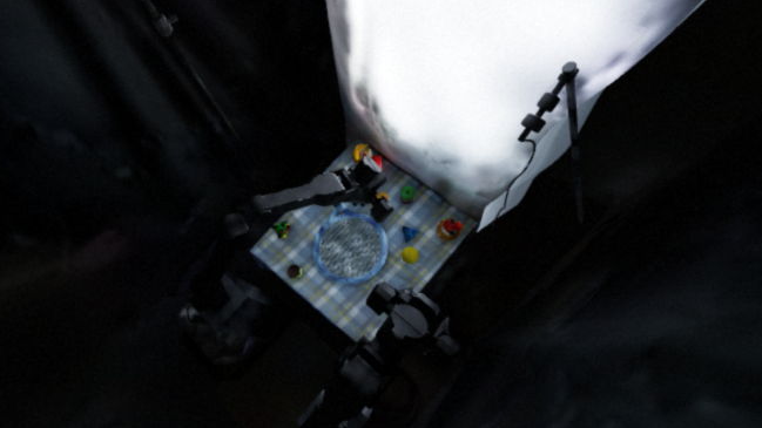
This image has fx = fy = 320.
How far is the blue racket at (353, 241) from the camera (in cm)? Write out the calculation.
True size ≈ 23.0 cm
Endpoints: (334, 281), (367, 215)
Size in the image = √((367 − 334)² + (281 − 215)²) = 74 px
Depth = focal length × true size / size in the image = 320 × 23.0 / 74 = 99.5 cm
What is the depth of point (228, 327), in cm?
103.4
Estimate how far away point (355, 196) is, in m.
0.846
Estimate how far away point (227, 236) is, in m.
0.721
